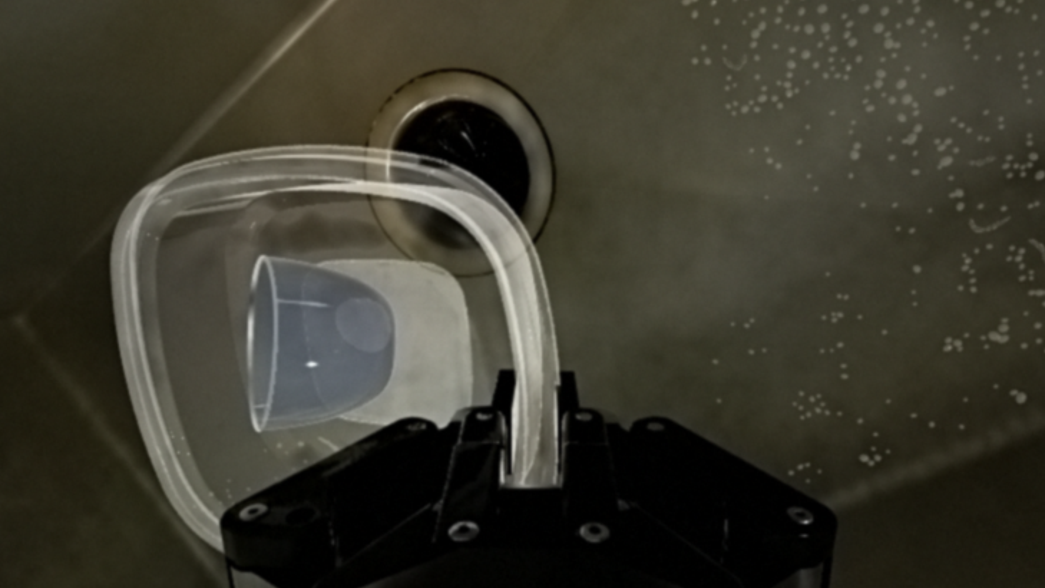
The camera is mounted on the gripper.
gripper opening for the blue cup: 0.050 meters
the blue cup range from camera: 0.201 meters
